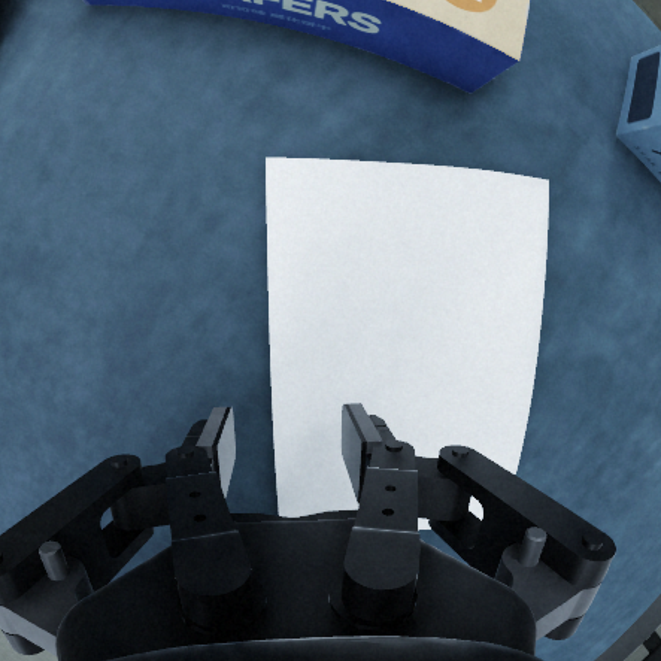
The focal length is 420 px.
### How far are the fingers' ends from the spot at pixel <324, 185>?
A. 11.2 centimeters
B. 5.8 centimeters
A. 11.2 centimeters

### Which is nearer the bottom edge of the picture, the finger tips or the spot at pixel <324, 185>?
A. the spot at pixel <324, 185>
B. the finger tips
B. the finger tips

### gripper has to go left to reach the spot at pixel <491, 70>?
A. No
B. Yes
A. No

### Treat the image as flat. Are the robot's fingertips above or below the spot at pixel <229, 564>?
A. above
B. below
A. above

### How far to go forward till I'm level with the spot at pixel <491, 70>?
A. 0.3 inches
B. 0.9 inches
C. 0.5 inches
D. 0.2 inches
B. 0.9 inches

